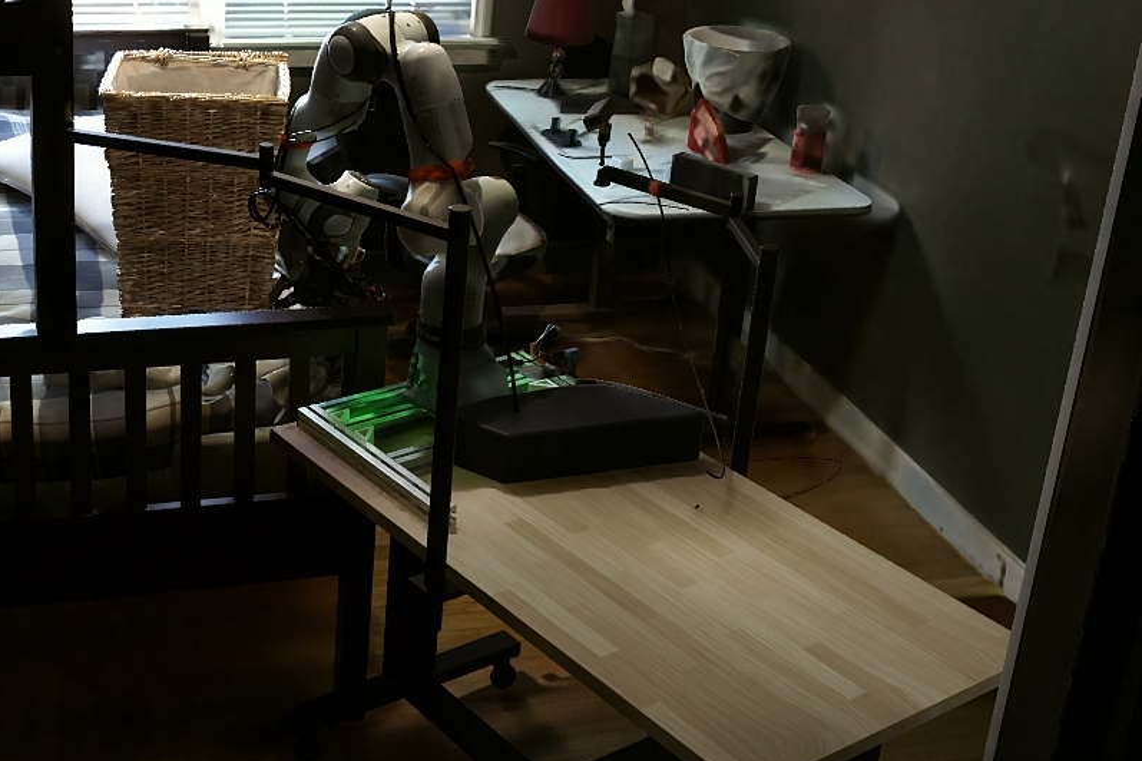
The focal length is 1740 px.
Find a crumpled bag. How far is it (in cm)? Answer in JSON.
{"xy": [658, 76], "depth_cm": 499.0}
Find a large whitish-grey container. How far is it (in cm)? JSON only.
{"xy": [737, 58], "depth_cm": 474.0}
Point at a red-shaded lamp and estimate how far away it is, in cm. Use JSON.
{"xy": [566, 7], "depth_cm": 501.4}
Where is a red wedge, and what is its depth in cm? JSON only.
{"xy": [709, 122], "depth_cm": 461.2}
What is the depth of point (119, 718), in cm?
347.0
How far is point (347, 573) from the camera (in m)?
3.358
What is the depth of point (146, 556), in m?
3.234
